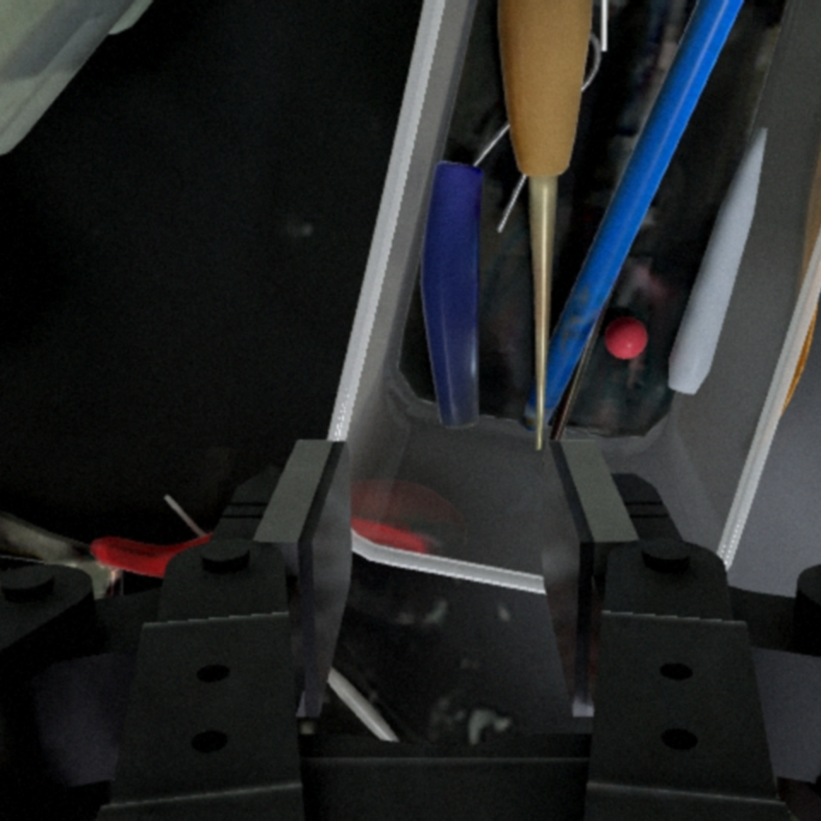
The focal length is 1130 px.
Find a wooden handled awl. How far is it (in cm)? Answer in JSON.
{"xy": [539, 52], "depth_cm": 21.1}
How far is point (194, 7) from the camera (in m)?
0.24
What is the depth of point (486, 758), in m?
0.09
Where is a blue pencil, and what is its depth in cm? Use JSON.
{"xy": [669, 115], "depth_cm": 20.4}
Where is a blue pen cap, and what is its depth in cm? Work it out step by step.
Location: (442, 289)
Edge pixels: (447, 427), (454, 162)
Apparent span = √((454 − 447)² + (427 − 162)²) = 265 px
Actual span ≈ 5.5 cm
Depth = focal length × actual span ÷ apparent span = 1130 × 5.5 ÷ 265 = 23.5 cm
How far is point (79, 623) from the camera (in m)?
0.11
